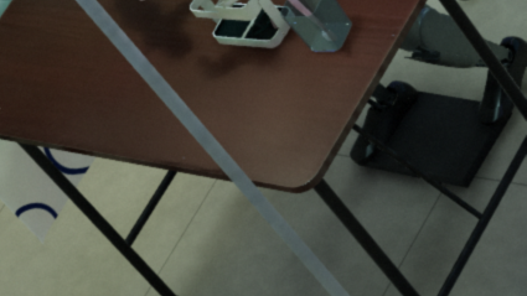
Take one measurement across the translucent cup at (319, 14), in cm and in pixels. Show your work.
Actual size ≈ 8.9 cm
Edge pixels: (297, 34), (337, 0)
Size in pixels = √((337 − 297)² + (34 − 0)²) = 52 px
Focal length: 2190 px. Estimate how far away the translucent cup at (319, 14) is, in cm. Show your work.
Distance = focal length × actual size / size in pixels = 2190 × 8.9 / 52 = 374.8 cm
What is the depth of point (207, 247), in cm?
474.0
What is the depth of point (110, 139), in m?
3.932
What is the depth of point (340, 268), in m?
4.464
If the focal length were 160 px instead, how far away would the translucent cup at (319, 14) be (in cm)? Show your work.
Distance = focal length × actual size / size in pixels = 160 × 8.9 / 52 = 27.4 cm
